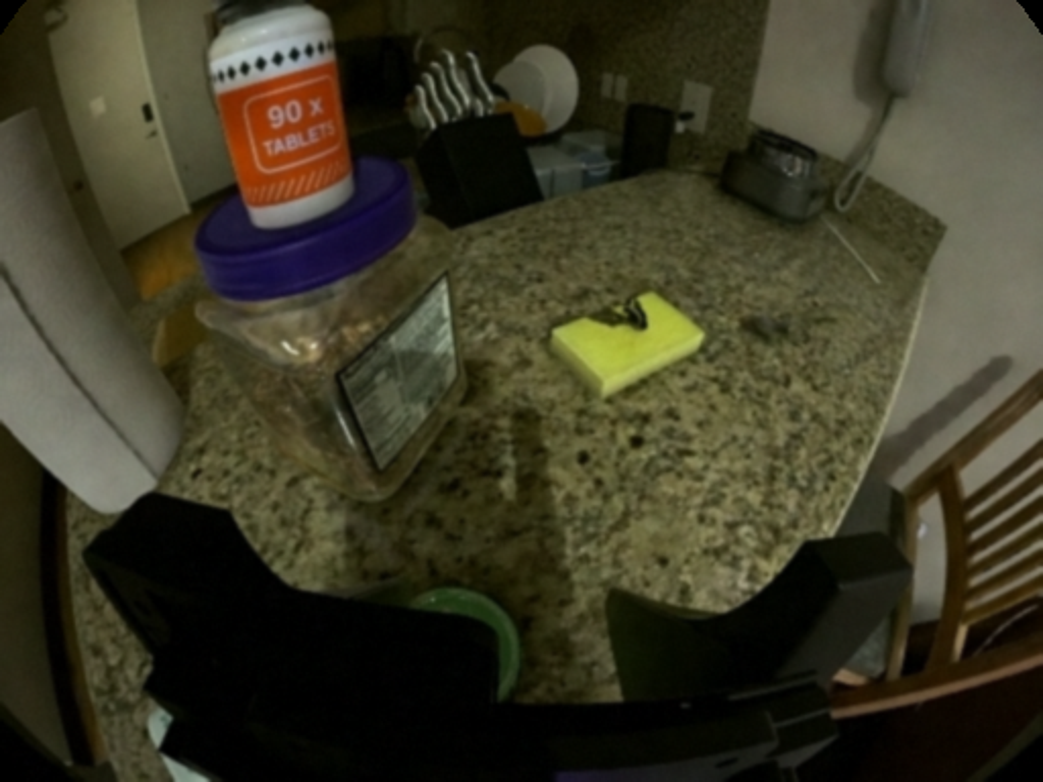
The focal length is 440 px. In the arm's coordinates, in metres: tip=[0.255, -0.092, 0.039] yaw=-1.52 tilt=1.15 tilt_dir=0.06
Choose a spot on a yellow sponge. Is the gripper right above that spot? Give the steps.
Yellow sponge: pixel (614, 363)
Where the gripper would land: (510, 624)
Gap right in the image: about 0.068 m
Gap up in the image: about 0.187 m
Image right, in the arm's axes = (cos(yaw), sin(yaw)) = (cos(-1.52), sin(-1.52)) = (0.051, -0.999)
Image up, in the arm's axes = (-sin(yaw), cos(yaw)) = (0.999, 0.051)
Move = gap right * image right + gap up * image up = 0.068 * (0.051, -0.999) + 0.187 * (0.999, 0.051) = (0.190, -0.058) m
Goal = tip + move = (0.255, -0.092) + (0.190, -0.058) = (0.445, -0.150) m
Distance to move = sqrt(0.190^2 + (-0.058)^2) = 0.199 m
Lined up (within 0.02 m)? 0.199 >= 0.02, so no
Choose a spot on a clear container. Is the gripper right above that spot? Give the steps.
Clear container: pixel (398, 351)
Where the gripper would land: (510, 624)
Gap right in the image: about -0.063 m
Gap up in the image: about 0.109 m
Image right, in the arm's axes = (cos(yaw), sin(yaw)) = (cos(-1.52), sin(-1.52)) = (0.051, -0.999)
Image up, in the arm's axes = (-sin(yaw), cos(yaw)) = (0.999, 0.051)
Move = gap right * image right + gap up * image up = -0.063 * (0.051, -0.999) + 0.109 * (0.999, 0.051) = (0.106, 0.068) m
Goal = tip + move = (0.255, -0.092) + (0.106, 0.068) = (0.361, -0.024) m
Distance to move = sqrt(0.106^2 + 0.068^2) = 0.126 m
Lined up (within 0.02 m)? 0.126 >= 0.02, so no
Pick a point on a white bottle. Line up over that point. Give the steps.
White bottle: pixel (296, 141)
Where the gripper would land: (510, 624)
Gap right in the image: about -0.085 m
Gap up in the image: about 0.106 m
Image right, in the arm's axes = (cos(yaw), sin(yaw)) = (cos(-1.52), sin(-1.52)) = (0.051, -0.999)
Image up, in the arm's axes = (-sin(yaw), cos(yaw)) = (0.999, 0.051)
Move = gap right * image right + gap up * image up = -0.085 * (0.051, -0.999) + 0.106 * (0.999, 0.051) = (0.102, 0.090) m
Goal = tip + move = (0.255, -0.092) + (0.102, 0.090) = (0.357, -0.002) m
Distance to move = sqrt(0.102^2 + 0.090^2) = 0.136 m
Lined up to begin with (within 0.02 m)? 0.136 >= 0.02, so no
